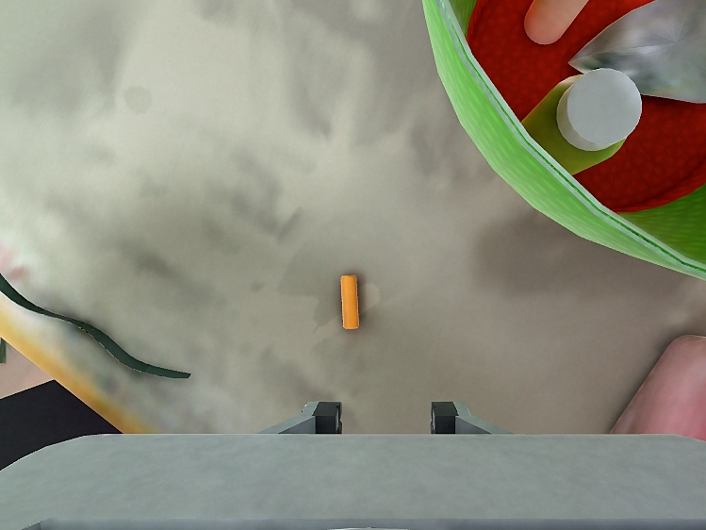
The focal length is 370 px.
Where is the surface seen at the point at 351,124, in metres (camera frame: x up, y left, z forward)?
(0.118, 0.000, 0.312)

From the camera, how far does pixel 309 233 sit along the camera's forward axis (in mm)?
318

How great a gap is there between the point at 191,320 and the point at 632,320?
0.374 metres

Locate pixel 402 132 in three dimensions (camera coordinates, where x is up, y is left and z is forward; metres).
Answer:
(0.111, -0.043, 0.307)

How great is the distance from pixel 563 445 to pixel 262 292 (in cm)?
26.3

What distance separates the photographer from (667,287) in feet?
0.933

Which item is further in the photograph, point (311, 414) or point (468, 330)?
point (468, 330)

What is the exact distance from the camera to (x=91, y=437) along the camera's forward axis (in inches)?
4.73

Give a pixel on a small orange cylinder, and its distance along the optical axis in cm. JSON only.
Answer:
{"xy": [351, 320], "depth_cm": 30.2}

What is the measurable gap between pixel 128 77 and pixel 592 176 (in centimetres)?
39.5

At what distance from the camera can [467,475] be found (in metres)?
0.089

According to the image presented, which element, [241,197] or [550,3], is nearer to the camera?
[550,3]

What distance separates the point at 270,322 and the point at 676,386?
1.052 ft

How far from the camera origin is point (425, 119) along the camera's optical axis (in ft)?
0.999

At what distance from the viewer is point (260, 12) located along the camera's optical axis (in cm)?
31.8

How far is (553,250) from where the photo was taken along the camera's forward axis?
0.967 ft

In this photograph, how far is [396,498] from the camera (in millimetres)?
83

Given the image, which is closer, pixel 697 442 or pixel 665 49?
pixel 697 442
